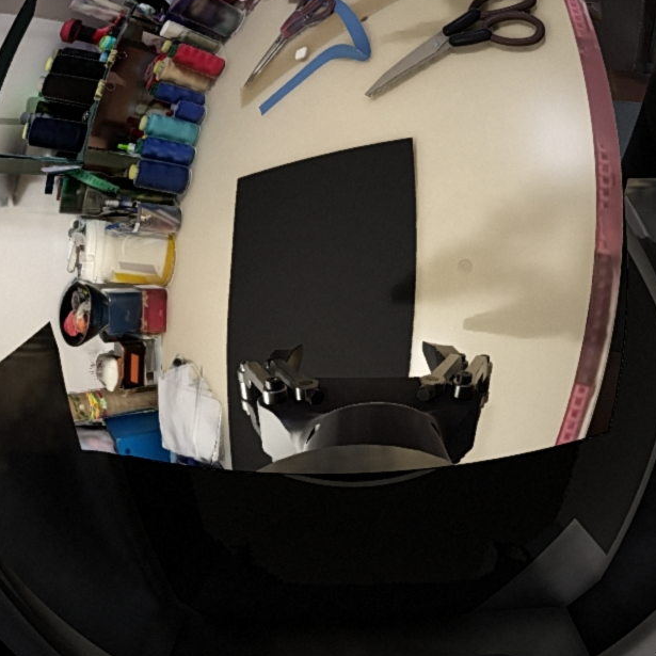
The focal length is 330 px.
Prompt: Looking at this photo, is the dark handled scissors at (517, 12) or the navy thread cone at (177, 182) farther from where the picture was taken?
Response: The navy thread cone

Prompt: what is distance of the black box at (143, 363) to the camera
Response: 593 millimetres

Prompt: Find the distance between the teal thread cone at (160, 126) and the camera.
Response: 437 millimetres

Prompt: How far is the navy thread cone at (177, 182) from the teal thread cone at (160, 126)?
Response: 111 millimetres

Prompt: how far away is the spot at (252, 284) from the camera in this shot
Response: 411 millimetres

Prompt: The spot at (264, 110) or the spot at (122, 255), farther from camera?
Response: The spot at (122, 255)

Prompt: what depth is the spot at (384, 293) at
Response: 291 millimetres

